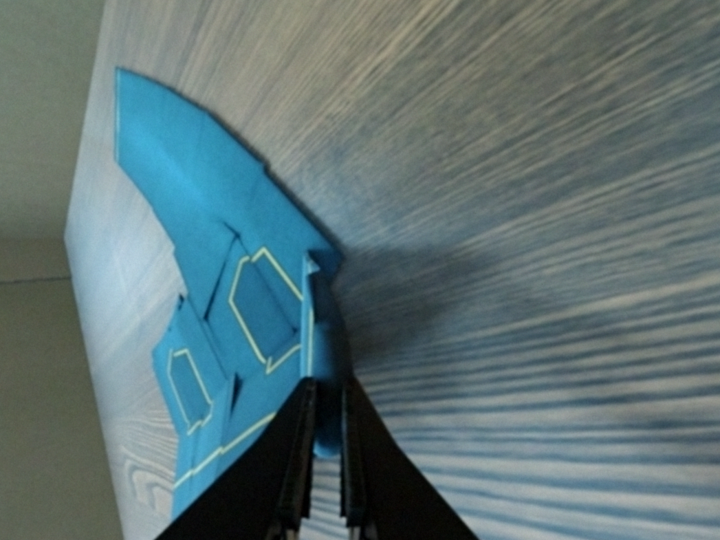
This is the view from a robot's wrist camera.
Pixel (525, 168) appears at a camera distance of 0.112 meters.
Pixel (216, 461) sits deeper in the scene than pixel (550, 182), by 0.073 meters.
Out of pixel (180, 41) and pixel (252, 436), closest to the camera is pixel (252, 436).
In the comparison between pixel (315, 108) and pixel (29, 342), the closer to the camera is pixel (315, 108).
